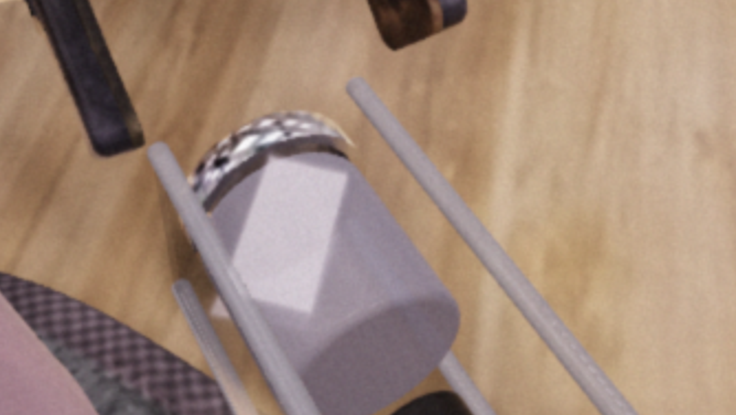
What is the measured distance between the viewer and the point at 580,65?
0.20m

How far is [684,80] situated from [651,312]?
5.9 centimetres

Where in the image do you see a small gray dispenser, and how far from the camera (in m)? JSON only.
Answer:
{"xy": [294, 303], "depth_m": 0.117}

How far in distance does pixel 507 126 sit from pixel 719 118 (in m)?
0.04

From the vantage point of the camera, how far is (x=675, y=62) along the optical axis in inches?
7.85

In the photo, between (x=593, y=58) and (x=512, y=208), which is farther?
(x=593, y=58)

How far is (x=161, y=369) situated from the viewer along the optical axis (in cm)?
15.1

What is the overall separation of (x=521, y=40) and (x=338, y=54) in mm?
40

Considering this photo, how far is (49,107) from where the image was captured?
0.627 feet

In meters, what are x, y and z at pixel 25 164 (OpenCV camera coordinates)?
(-0.068, -0.008, 0.182)

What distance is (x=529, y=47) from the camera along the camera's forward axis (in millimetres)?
202

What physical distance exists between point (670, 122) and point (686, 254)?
0.03 metres

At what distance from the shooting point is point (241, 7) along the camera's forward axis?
0.21 metres

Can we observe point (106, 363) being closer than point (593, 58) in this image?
Yes

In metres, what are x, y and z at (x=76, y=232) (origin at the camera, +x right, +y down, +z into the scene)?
(-0.054, 0.005, 0.172)

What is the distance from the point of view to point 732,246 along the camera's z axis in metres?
0.17

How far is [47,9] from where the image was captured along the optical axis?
12.4 cm
